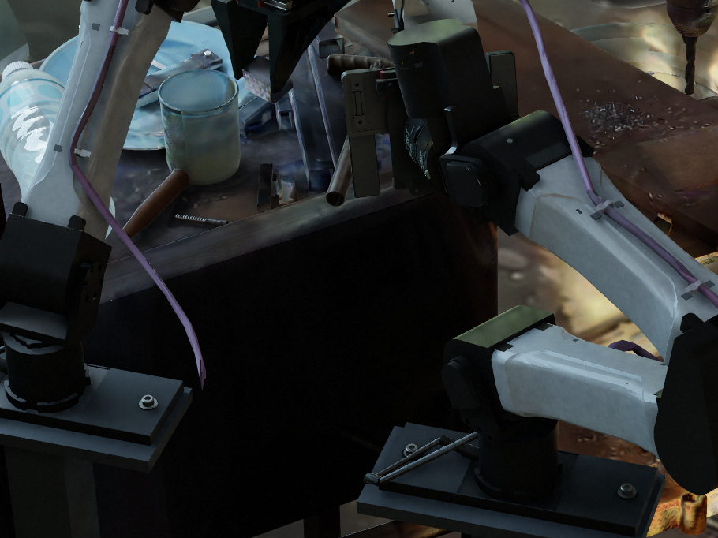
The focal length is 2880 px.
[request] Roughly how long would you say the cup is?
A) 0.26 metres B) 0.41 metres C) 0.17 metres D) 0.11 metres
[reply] D) 0.11 metres
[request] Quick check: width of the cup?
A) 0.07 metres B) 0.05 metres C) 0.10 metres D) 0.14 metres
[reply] A) 0.07 metres
